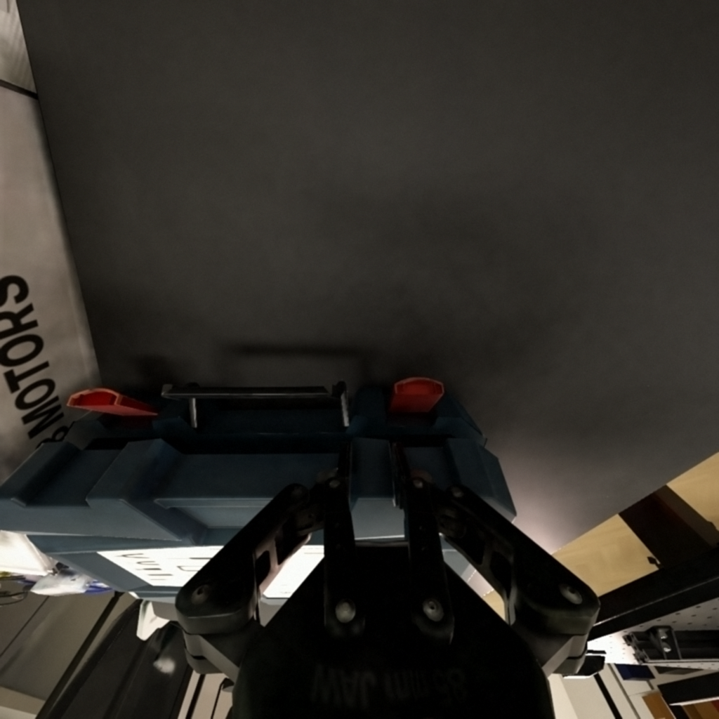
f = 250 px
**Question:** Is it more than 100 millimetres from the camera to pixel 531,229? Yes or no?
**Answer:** Yes

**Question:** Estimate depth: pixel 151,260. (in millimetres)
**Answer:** 184

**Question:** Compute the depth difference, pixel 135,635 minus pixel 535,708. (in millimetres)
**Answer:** 903

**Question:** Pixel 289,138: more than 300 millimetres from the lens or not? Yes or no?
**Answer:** No

